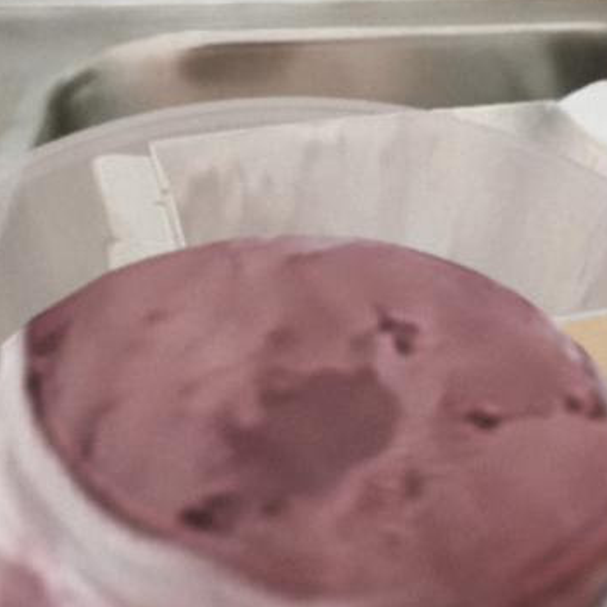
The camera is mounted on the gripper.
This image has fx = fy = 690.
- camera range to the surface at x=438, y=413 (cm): 7.7
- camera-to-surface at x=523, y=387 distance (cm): 8.0
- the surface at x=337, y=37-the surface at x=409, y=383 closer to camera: surface at x=409, y=383
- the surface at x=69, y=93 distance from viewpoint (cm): 39.3
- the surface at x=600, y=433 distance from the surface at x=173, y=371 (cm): 4.7
